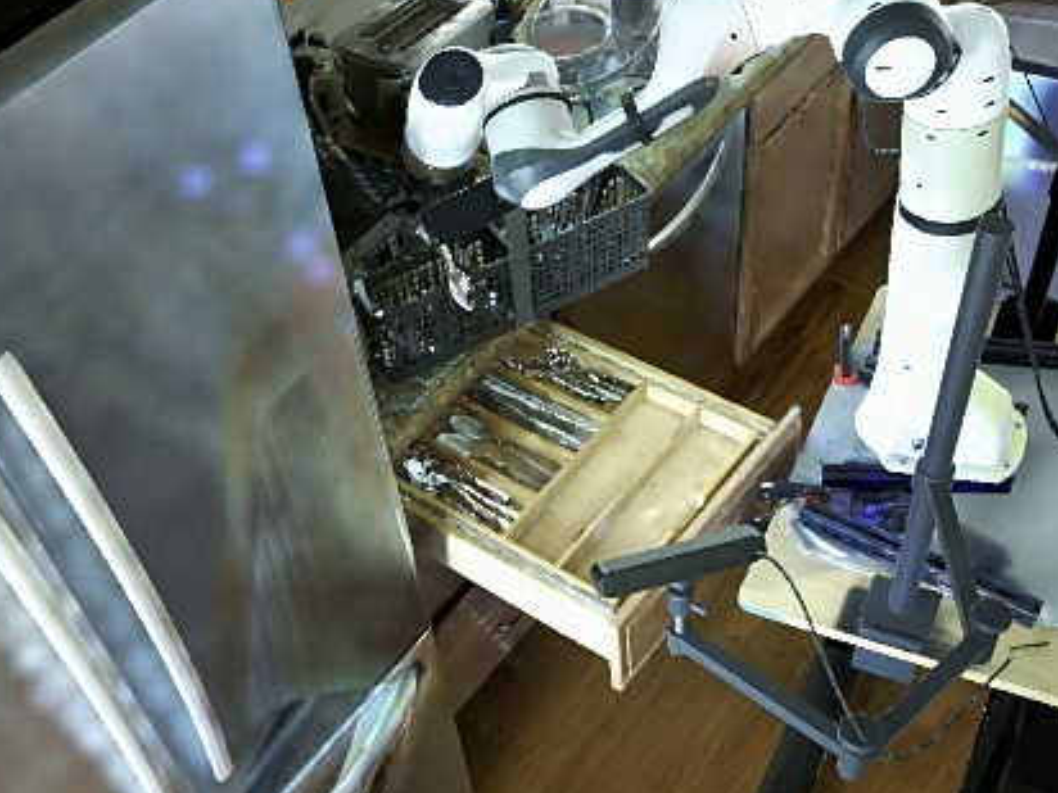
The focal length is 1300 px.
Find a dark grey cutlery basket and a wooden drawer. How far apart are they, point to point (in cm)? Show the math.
Dark grey cutlery basket: at (507, 275), depth ~ 194.4 cm
Wooden drawer: at (658, 491), depth ~ 193.6 cm
Difference across the image ~ 39.4 cm
Depth difference = 194.4 - 193.6 = 0.8 cm
Total distance = sqrt(difference across the image**2 + depth difference**2) = sqrt(39.4**2 + 0.8**2) = 39.4 cm
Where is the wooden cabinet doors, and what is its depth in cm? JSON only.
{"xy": [774, 278], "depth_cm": 293.0}
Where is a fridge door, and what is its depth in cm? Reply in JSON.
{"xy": [124, 296], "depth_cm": 119.3}
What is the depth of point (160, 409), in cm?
129.7
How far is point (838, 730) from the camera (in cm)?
123.0
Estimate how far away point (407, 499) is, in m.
1.956
